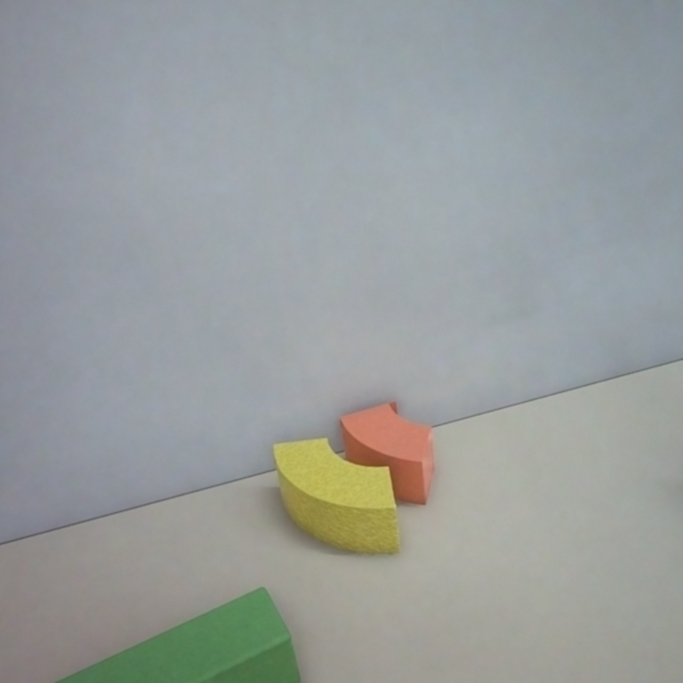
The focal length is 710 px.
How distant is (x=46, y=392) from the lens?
581 mm

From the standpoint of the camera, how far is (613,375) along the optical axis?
0.75m

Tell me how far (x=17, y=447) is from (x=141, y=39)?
0.34 metres

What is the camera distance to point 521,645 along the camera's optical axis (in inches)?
19.02

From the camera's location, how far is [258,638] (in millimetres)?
453

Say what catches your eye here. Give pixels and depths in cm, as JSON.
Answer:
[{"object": "red block", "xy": [365, 435], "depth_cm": 62.8}, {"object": "yellow curved block", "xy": [315, 499], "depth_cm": 56.5}]

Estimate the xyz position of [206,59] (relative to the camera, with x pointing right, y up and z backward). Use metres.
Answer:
(-0.096, 0.201, -0.504)

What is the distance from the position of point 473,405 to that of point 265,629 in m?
0.34

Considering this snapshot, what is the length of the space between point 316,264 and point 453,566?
0.27 meters

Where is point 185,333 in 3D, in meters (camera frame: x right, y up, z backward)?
(-0.131, 0.007, -0.592)

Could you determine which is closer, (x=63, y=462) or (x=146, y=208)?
(x=146, y=208)

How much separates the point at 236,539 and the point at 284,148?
0.33 metres

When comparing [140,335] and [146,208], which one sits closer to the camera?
[146,208]

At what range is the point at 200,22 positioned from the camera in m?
0.49

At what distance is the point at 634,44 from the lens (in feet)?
1.94

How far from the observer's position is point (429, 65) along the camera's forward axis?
1.805 feet

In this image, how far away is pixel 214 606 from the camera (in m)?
0.54

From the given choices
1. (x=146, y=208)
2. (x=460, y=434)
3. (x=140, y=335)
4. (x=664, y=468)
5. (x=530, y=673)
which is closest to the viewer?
(x=530, y=673)
